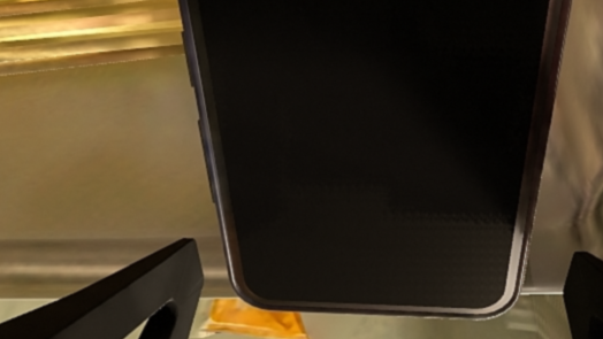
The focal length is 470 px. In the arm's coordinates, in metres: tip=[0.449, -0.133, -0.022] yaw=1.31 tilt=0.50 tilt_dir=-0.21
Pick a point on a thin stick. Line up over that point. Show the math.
Thin stick: pixel (30, 5)
Going straight down, the gripper lands at: (381, 240)
Offset right in the picture ~ -0.100 m
Offset up in the picture ~ 0.021 m
Picture right, in the arm's axes = (cos(yaw), sin(yaw)) = (cos(1.31), sin(1.31)) = (0.258, 0.966)
Picture up, in the arm's axes = (-sin(yaw), cos(yaw)) = (-0.966, 0.258)
Move = offset right * picture right + offset up * picture up = -0.100 * (0.258, 0.966) + 0.021 * (-0.966, 0.258) = (-0.046, -0.091) m
Target = tip + move = (0.449, -0.133) + (-0.046, -0.091) = (0.403, -0.224) m
Length of the move = sqrt((-0.046)**2 + (-0.091)**2) = 0.102 m
Lined up already (within 0.02 m)? 0.102 >= 0.02, so no
